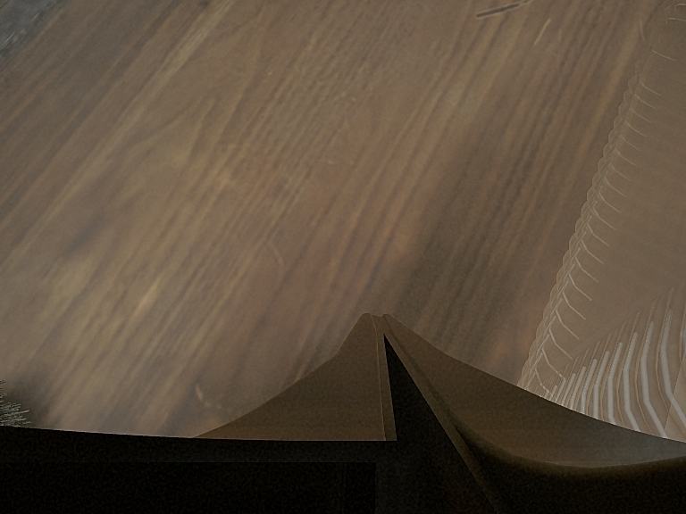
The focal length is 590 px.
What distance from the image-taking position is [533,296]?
22.3cm

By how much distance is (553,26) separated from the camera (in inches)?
10.87

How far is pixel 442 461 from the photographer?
0.051 m

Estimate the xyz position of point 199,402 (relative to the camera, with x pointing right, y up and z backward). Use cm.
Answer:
(-5.0, -5.1, -20.5)

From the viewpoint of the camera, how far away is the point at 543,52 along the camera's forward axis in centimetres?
27.0

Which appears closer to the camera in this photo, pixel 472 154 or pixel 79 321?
pixel 79 321

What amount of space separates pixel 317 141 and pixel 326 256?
0.053 metres

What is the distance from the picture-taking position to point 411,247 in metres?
0.230

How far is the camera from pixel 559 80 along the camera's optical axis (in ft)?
0.864

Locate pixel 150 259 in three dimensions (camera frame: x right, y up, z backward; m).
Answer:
(-0.074, -0.001, -0.226)

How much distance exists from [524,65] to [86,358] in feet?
0.723

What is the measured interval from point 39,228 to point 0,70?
8.4 cm

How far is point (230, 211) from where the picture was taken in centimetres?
23.5

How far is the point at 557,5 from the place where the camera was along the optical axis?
281 millimetres

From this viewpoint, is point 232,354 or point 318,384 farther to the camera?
point 232,354

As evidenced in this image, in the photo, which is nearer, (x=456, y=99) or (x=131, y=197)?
(x=131, y=197)

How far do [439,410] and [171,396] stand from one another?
0.170 m
